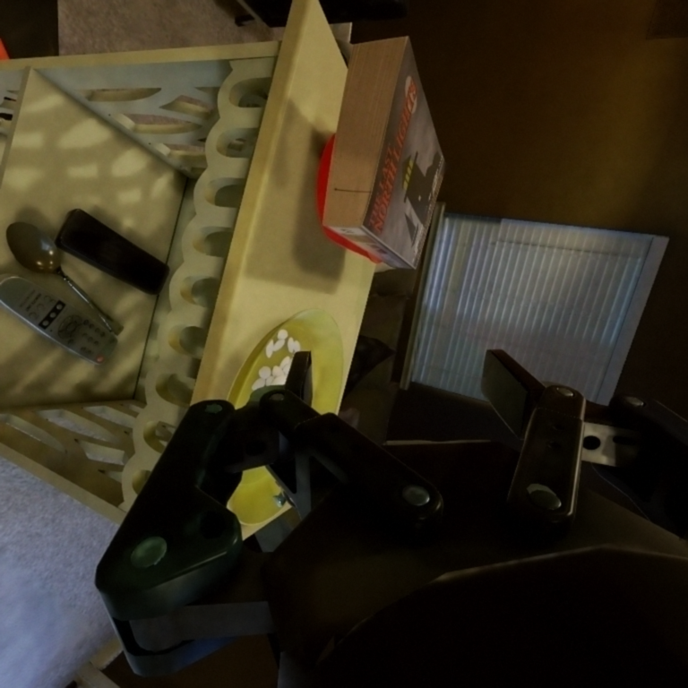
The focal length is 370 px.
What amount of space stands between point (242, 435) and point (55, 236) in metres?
0.472

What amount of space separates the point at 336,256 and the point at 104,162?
1.143 feet

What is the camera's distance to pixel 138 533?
0.070 m

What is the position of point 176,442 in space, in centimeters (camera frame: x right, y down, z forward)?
(-4.3, 2.5, 9.5)

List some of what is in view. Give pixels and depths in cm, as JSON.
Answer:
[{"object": "spoon", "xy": [31, 253], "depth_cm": 42.0}, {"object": "grey remote", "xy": [47, 305], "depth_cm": 42.7}, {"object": "black slab", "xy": [96, 247], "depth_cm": 46.7}]

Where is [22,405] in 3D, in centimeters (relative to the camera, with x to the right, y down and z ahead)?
(-39.4, 7.5, 45.0)

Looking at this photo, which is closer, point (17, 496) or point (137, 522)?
point (137, 522)

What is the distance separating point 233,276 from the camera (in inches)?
9.63

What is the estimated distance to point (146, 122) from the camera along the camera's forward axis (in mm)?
1312

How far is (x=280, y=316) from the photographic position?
30.0cm

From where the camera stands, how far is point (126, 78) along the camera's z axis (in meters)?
0.356

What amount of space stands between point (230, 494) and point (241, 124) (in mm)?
279

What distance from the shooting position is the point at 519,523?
0.070m

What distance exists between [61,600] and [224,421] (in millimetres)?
1978

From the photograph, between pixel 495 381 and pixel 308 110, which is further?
pixel 308 110

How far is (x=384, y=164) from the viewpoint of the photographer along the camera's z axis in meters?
0.222

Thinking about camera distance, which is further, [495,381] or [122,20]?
[122,20]

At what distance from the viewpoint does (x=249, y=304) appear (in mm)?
258
